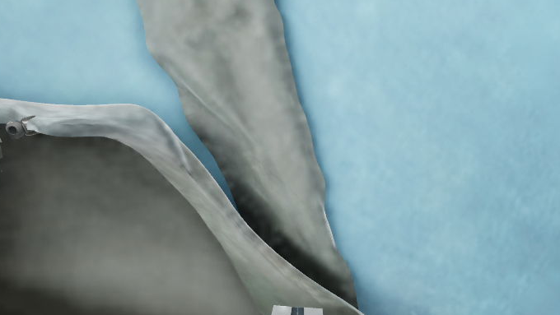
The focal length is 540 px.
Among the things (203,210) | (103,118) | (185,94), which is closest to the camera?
(103,118)

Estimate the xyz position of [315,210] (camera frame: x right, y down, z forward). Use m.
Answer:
(0.013, 0.020, 0.200)

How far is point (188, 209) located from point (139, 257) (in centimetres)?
2.6

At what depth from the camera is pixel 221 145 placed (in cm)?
20.1

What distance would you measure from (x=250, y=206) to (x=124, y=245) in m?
0.049

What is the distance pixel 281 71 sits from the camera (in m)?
0.195

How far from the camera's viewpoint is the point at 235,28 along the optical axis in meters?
0.192

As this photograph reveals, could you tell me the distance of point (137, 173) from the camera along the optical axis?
198 mm

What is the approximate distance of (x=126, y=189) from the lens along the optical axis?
20.0 centimetres

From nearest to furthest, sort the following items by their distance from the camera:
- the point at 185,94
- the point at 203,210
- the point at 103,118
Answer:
the point at 103,118, the point at 203,210, the point at 185,94

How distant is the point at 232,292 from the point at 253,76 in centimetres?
8.3

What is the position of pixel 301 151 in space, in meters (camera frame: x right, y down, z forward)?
(0.008, -0.002, 0.197)

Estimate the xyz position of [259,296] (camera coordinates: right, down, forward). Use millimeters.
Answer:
(-7, 48, 187)

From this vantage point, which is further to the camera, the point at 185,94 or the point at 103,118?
the point at 185,94

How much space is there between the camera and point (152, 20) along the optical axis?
19.2 cm

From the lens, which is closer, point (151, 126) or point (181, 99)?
point (151, 126)

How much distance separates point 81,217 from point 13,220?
24 mm

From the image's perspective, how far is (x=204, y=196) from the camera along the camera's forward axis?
17.1 cm

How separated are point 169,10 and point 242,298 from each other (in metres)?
0.110

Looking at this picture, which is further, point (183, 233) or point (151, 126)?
point (183, 233)

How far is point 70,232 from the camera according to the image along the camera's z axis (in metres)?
0.200

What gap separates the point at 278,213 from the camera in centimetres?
20.0
